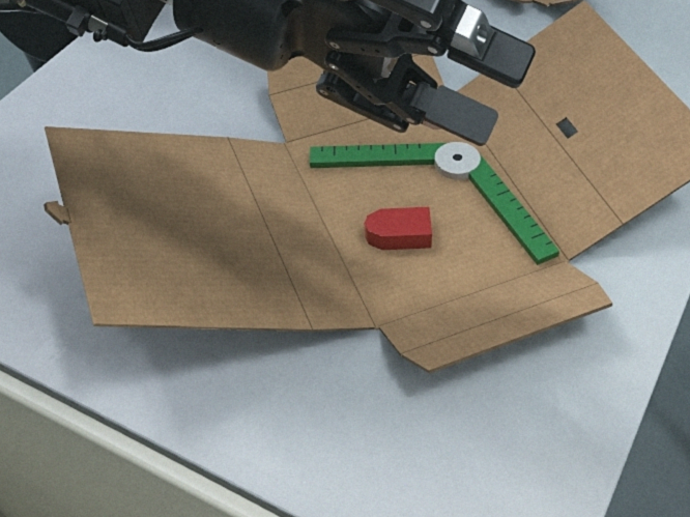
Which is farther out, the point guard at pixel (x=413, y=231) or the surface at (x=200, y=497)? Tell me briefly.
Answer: The point guard at pixel (x=413, y=231) is more distant.
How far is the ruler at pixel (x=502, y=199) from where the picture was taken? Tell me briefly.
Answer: That's 651 mm.
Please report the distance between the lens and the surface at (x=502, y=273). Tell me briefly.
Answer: The surface at (x=502, y=273) sits about 614 mm away.
